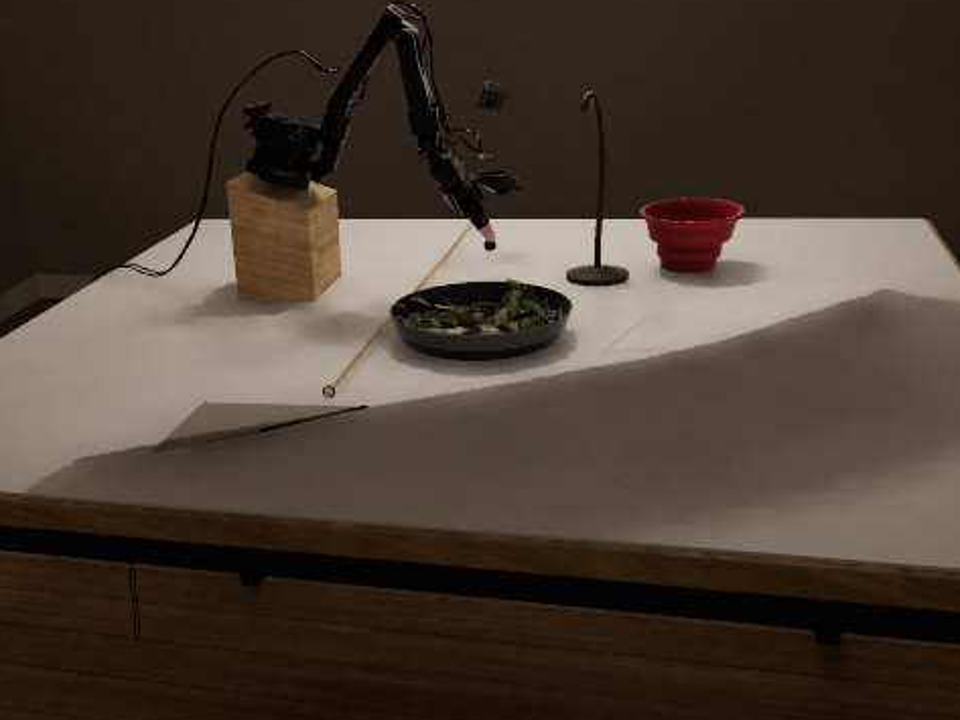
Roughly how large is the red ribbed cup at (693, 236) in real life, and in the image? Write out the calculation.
True span ≈ 10.7 cm
Opposite edges: (649, 236), (732, 236)
Apparent span = 732 − 649 = 83 px
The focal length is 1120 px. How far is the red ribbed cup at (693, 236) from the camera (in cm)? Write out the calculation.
Depth = focal length × true span ÷ apparent span = 1120 × 10.7 ÷ 83 = 144.4 cm
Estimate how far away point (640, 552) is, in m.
0.88
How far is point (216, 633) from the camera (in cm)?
217.3
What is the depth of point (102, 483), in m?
1.06
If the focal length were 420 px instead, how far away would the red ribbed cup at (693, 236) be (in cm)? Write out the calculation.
Depth = focal length × true span ÷ apparent span = 420 × 10.7 ÷ 83 = 54.1 cm
